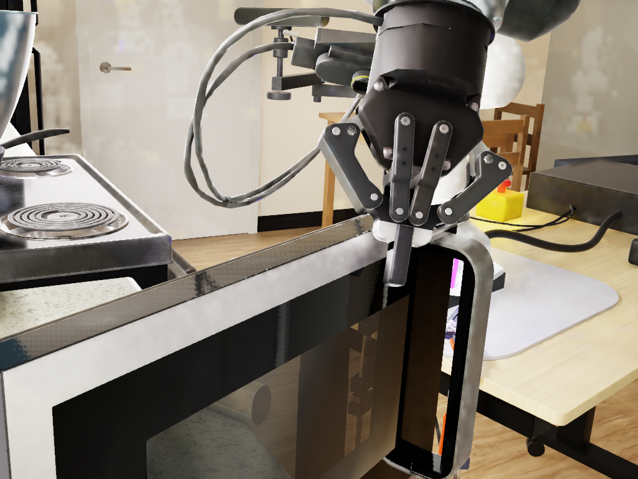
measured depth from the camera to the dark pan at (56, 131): 169cm.
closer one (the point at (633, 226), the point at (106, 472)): The point at (106, 472).
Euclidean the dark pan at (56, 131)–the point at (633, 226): 133cm.
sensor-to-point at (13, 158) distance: 173cm.
